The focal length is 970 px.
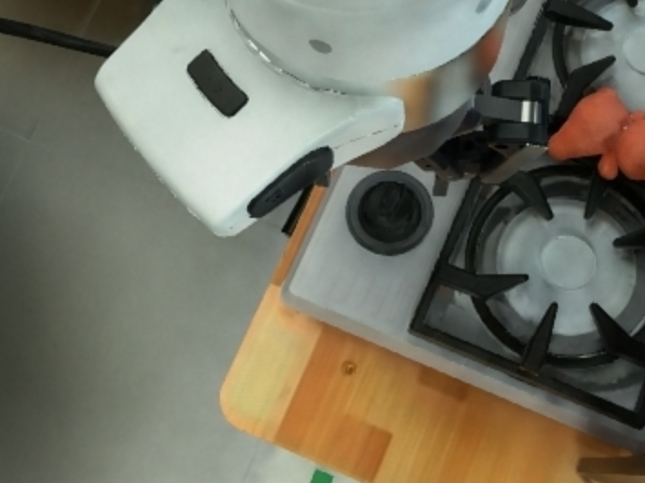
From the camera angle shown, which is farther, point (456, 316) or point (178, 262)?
point (178, 262)

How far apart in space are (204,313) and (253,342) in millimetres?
600

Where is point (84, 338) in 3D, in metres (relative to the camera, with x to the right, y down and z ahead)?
(-0.274, 0.112, 1.156)

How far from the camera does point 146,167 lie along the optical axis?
1.201 meters

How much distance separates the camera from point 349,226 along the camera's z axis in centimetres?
55.6

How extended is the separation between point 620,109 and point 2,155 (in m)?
0.891

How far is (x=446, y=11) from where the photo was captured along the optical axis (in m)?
0.241

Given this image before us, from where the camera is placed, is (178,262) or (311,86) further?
(178,262)

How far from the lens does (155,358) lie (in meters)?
1.144

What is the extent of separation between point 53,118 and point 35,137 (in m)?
0.031

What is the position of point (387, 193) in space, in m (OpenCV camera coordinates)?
(0.037, -0.027, 0.544)

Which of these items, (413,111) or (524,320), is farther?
(524,320)

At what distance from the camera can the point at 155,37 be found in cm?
29.0

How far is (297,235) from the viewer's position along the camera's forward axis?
0.575 metres

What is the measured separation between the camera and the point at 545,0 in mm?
573

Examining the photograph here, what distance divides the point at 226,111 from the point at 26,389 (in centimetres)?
94.2

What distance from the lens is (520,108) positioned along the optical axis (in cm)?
38.7
